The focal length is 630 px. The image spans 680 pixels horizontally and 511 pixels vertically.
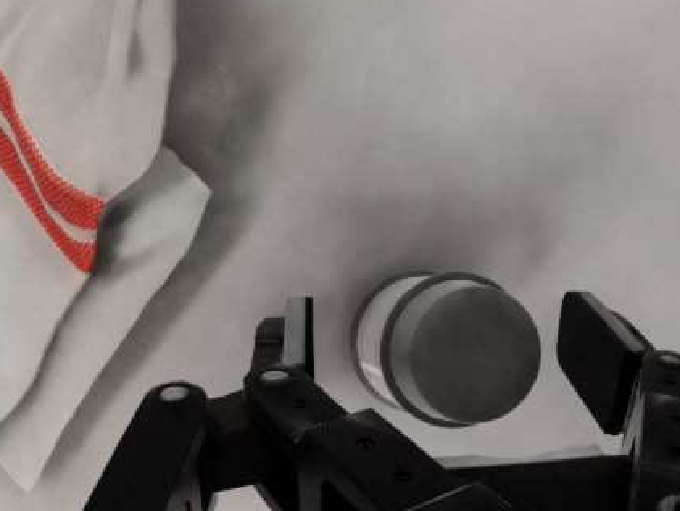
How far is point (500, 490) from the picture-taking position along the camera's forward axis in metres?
0.087

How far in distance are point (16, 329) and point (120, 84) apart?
0.255ft

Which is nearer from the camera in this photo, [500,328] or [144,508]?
[144,508]

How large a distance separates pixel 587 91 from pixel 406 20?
69 mm

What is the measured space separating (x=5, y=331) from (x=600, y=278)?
0.189 m

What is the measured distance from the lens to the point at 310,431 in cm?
9.1

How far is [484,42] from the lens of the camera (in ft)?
0.681

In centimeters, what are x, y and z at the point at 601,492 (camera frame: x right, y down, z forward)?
(4.0, 3.6, 8.5)

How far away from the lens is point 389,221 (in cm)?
20.0

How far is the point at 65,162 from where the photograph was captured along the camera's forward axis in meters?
0.141

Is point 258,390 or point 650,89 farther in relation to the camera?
point 650,89

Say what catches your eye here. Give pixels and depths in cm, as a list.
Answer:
- red striped towel (36,199): 16.0 cm
- pepper shaker (422,336): 12.7 cm

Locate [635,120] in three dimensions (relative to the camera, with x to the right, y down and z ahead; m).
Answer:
(0.108, -0.049, 0.209)

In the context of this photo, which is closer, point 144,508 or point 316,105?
point 144,508

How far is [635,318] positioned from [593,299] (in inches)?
2.52

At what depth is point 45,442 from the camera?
167 millimetres

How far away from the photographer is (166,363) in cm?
19.1

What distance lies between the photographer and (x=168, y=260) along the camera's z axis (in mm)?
162
